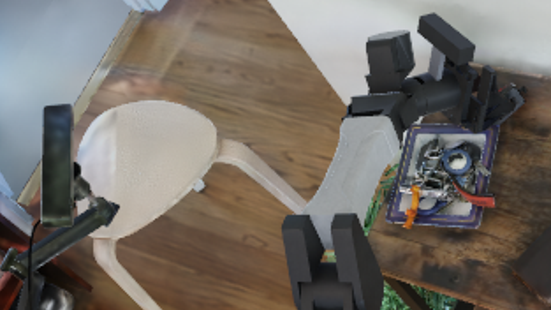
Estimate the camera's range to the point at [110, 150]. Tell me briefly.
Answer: Around 2.45m.
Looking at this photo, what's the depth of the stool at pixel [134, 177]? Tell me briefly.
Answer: Estimated at 2.36m.
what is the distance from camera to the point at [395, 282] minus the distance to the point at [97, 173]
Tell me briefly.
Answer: Just about -0.74m.
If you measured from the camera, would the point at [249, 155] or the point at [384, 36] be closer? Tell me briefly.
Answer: It's the point at [384, 36].
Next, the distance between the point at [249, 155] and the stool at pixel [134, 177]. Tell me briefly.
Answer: Just about 0.24m.
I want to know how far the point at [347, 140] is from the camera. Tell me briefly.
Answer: The camera is 1.42m from the point at [347, 140].
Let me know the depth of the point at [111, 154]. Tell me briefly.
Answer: It's 2.44m away.
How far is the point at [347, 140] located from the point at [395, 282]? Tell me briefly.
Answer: approx 0.35m
